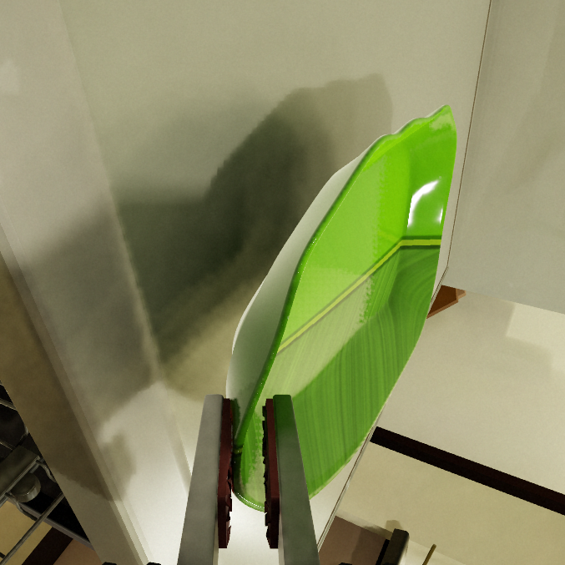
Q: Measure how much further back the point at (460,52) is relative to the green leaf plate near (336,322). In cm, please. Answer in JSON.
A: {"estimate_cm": 24.5}
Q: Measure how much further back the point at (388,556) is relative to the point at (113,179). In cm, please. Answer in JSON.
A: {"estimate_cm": 114.1}
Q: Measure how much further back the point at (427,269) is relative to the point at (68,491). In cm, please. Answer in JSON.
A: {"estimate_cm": 15.2}
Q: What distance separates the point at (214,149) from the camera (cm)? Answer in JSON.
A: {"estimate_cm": 18.9}
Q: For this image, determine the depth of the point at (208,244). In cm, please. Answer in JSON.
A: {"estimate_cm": 20.0}
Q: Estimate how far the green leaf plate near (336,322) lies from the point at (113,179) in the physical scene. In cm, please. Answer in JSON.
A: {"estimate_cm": 14.1}
